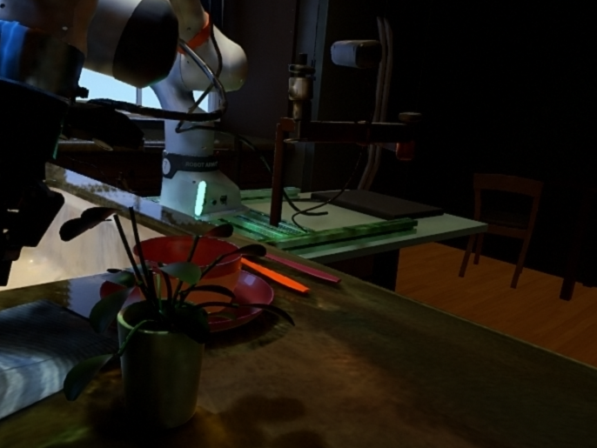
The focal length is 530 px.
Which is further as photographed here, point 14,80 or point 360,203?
point 360,203

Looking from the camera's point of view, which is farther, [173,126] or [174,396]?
[173,126]

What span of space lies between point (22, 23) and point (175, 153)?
72.9 centimetres

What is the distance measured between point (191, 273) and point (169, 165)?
2.859 ft

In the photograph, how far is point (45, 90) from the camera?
1.510ft

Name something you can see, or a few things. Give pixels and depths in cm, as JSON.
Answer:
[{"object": "plant", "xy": [180, 333], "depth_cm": 35.0}]

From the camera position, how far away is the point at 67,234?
1.272ft

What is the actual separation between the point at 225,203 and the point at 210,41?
361 millimetres

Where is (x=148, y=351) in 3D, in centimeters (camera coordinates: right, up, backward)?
(-10.0, -8.5, -34.8)

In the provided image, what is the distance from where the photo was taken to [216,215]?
1211mm

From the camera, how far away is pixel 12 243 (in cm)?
45.8

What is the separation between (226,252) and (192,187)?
23.05 inches

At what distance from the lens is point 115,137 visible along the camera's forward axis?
529mm

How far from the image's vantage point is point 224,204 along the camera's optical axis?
1252 millimetres

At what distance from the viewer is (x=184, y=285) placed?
52.9 cm

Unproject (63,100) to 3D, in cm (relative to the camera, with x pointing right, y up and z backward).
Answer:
(-21.9, 11.4, -49.0)

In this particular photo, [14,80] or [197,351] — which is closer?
[197,351]

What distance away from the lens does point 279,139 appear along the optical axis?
1.240m
